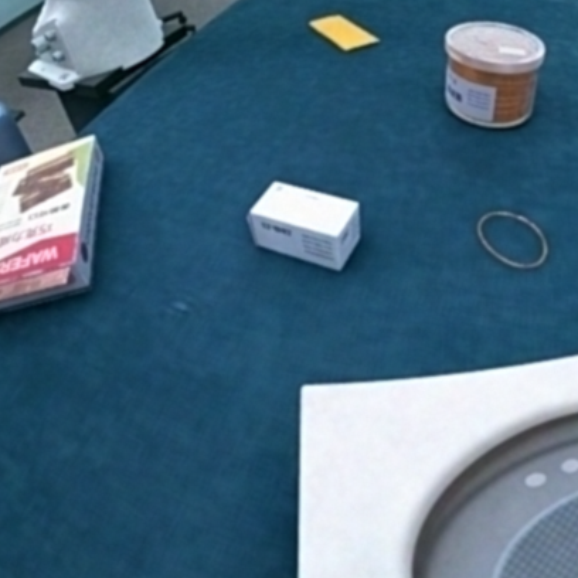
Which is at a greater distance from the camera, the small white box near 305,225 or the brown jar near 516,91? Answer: The brown jar.
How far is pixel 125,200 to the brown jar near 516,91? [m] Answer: 0.320 m.
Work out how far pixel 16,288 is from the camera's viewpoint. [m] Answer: 0.272 m.
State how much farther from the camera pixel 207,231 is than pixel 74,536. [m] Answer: 0.115 m.
